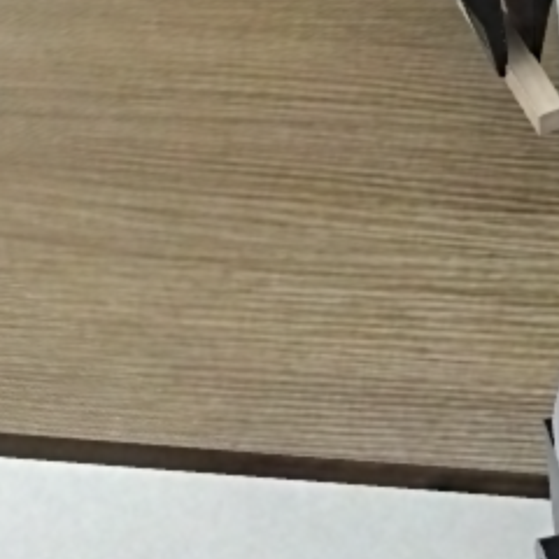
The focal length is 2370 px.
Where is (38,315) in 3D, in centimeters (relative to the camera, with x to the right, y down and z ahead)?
(-8.5, 1.3, 83.5)

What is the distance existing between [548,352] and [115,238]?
0.533ft

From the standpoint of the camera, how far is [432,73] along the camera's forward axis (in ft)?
2.896

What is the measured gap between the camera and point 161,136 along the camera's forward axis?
2.881 feet

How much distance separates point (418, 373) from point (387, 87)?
12.9 cm

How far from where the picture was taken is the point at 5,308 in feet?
2.750

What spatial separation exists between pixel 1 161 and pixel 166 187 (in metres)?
0.065

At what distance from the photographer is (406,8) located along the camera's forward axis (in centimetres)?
90.4

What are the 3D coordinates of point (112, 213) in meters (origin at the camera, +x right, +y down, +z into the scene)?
(-0.060, -0.024, 0.859)

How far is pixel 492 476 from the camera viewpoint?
30.75 inches

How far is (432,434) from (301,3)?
20.4cm

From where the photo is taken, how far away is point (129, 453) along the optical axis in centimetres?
80.4

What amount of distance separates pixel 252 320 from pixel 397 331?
51mm

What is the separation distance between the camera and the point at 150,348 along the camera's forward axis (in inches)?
32.34

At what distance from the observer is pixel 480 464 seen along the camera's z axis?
2.558ft

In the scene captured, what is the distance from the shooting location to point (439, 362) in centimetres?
80.5

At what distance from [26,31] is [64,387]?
0.556 ft

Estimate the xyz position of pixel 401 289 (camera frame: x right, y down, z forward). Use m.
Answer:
(0.042, 0.004, 0.825)
